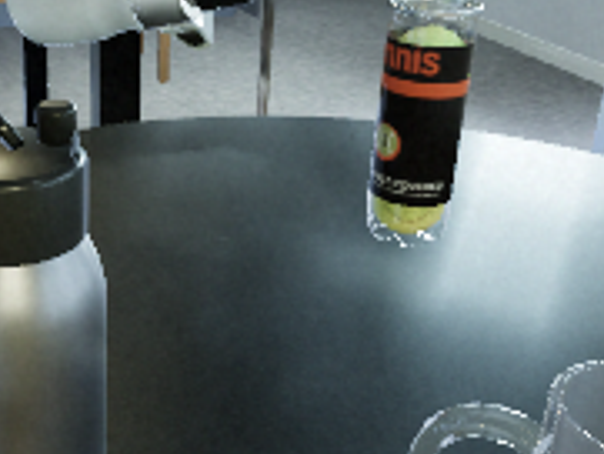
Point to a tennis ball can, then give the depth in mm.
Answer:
(425, 41), 793 mm

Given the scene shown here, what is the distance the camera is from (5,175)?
31.6cm

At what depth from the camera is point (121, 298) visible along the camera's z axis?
2.447ft

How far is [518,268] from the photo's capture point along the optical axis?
866mm

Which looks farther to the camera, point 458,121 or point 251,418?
point 458,121

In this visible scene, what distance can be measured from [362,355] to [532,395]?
0.11m

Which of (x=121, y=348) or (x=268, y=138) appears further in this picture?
(x=268, y=138)

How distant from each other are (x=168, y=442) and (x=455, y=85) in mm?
399

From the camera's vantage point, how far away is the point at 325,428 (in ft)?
2.06

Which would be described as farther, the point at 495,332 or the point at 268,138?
the point at 268,138

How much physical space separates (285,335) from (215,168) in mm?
340

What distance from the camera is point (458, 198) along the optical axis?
998 mm

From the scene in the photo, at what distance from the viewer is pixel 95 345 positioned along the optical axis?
0.36 meters

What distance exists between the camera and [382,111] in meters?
0.84

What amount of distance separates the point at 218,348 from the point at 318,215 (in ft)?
0.88

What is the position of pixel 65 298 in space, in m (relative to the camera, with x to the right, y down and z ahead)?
(-0.088, 0.027, 0.338)

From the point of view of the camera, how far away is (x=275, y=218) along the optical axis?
0.91 m

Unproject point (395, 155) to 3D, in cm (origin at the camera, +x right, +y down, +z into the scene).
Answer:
(7.7, -6.3, 84.1)
